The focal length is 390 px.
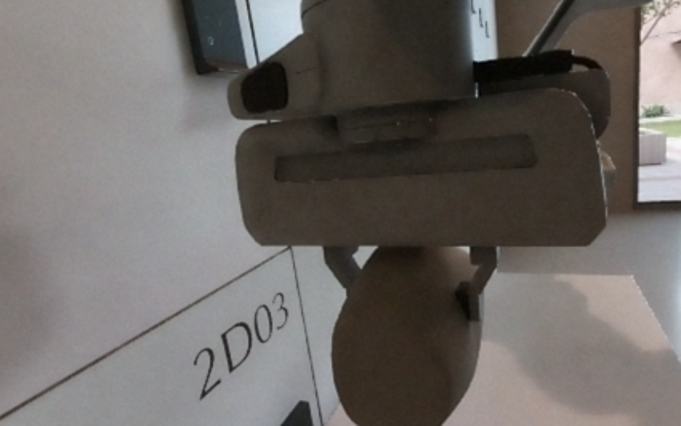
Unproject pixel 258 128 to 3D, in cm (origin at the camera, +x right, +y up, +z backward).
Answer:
(-4.0, 4.7, -22.2)

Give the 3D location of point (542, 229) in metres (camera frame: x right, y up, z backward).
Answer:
(0.098, -0.008, -0.172)

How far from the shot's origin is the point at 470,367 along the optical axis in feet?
0.679

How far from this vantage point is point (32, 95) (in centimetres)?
23.0

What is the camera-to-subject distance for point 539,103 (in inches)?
6.36

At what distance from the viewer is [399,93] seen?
0.167 metres

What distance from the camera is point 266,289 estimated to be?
1.297 feet

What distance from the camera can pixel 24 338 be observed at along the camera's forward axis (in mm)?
225

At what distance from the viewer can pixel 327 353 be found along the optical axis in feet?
1.623

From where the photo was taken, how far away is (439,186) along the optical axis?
19.1cm

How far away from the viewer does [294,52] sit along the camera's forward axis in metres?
0.191

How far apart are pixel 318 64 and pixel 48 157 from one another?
160 mm

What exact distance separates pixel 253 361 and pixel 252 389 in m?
0.025

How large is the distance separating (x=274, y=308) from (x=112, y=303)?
165 mm

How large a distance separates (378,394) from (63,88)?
24.1 centimetres

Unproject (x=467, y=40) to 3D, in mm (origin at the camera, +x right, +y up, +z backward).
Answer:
(63, 82, -176)
